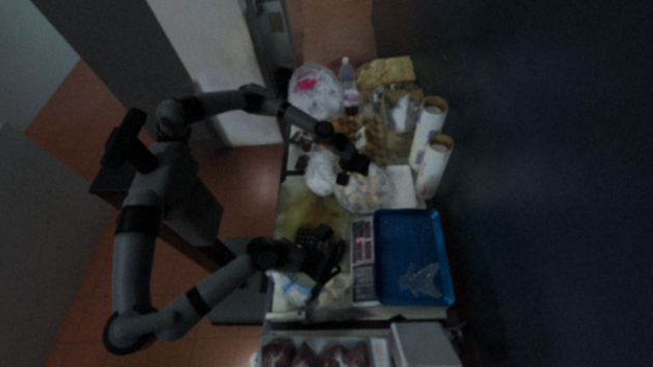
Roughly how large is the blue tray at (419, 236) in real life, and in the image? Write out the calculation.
Actual span ≈ 32.2 cm
Edge pixels: (412, 209), (415, 306)
Span in the image = √((415 − 412)² + (306 − 209)²) = 97 px
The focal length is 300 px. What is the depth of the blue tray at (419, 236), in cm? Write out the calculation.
Distance = focal length × actual span / span in the image = 300 × 32.2 / 97 = 99.6 cm
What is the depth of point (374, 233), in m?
1.046
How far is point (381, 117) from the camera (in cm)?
141.8
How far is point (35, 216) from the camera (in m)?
1.722
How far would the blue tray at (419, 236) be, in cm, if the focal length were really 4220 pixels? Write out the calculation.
Distance = focal length × actual span / span in the image = 4220 × 32.2 / 97 = 1400.9 cm
